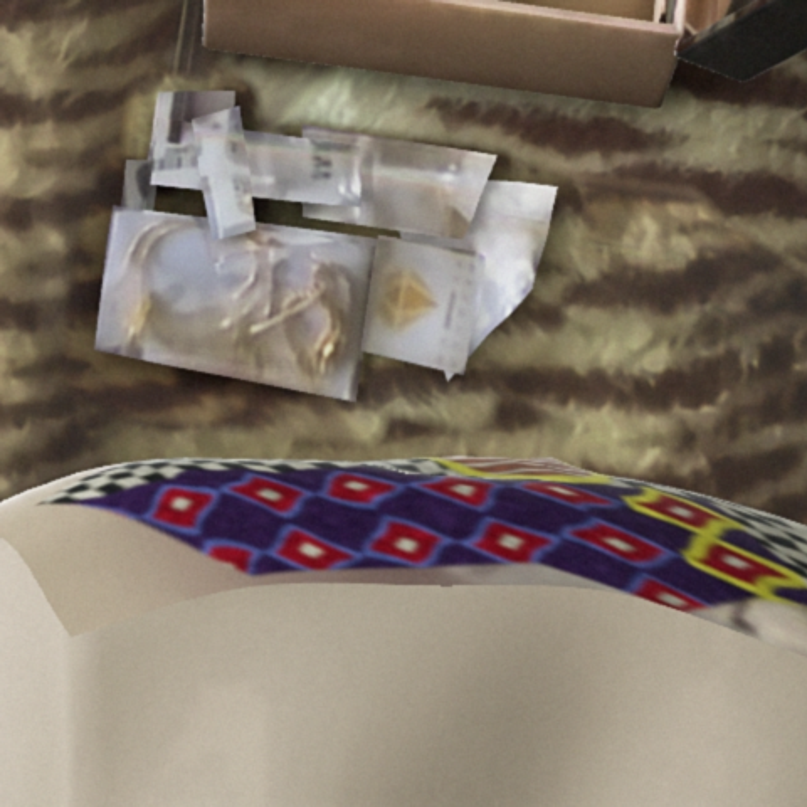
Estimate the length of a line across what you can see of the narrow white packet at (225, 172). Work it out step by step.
Physical size ≈ 1.5 cm
Opposite edges: (200, 177), (248, 169)
Size in pixels = √((248 - 200)² + (177 - 169)²) = 49 px
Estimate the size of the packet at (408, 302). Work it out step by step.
Physical size ≈ 3.5 cm
Opposite edges: (368, 296), (479, 314)
Size in pixels = √((479 - 368)² + (314 - 296)²) = 112 px
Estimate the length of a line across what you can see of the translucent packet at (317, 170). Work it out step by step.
Physical size ≈ 3.5 cm
Opposite edges: (248, 163), (361, 176)
Size in pixels = √((361 - 248)² + (176 - 163)²) = 114 px
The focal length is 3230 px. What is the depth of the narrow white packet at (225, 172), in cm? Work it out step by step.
Distance from the camera = focal length · physical size / size in pixels = 3230 · 1.5 / 49 = 98.9 cm
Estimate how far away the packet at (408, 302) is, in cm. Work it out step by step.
Distance from the camera = focal length · physical size / size in pixels = 3230 · 3.5 / 112 = 100.9 cm
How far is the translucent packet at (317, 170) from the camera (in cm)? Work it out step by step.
Distance from the camera = focal length · physical size / size in pixels = 3230 · 3.5 / 114 = 99.2 cm
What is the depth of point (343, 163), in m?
1.017
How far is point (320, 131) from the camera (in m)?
1.024
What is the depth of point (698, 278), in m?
1.028
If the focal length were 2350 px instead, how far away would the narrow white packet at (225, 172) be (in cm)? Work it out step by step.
Distance from the camera = focal length · physical size / size in pixels = 2350 · 1.5 / 49 = 71.9 cm
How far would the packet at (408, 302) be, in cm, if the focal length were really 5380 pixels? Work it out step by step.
Distance from the camera = focal length · physical size / size in pixels = 5380 · 3.5 / 112 = 168.1 cm
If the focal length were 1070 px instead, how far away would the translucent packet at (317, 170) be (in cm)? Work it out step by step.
Distance from the camera = focal length · physical size / size in pixels = 1070 · 3.5 / 114 = 32.9 cm
